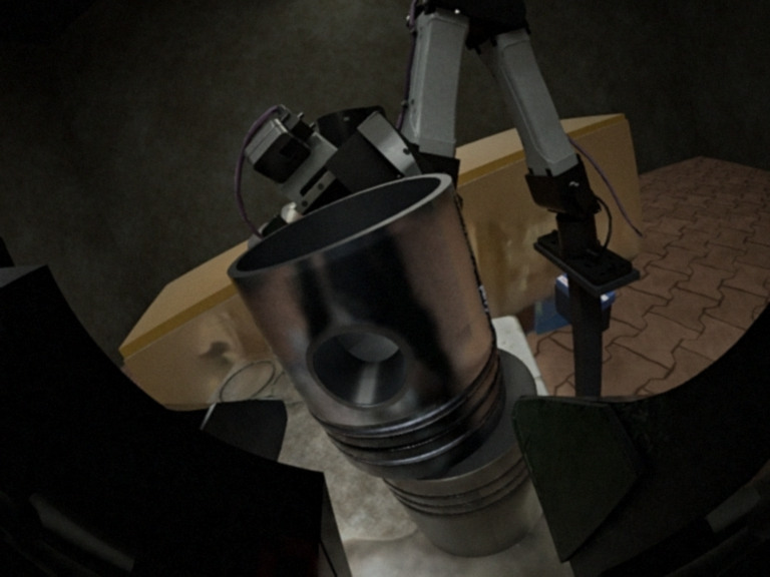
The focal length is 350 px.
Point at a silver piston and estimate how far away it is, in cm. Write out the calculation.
Pixel: (395, 373)
Opposite edges: (288, 379), (485, 295)
Size in the image = √((485 − 288)² + (379 − 295)²) = 214 px
Real size ≈ 8.8 cm
Distance = focal length × real size / size in the image = 350 × 8.8 / 214 = 14.4 cm
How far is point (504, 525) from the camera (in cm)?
17.0
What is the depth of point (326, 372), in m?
0.13
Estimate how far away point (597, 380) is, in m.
0.57
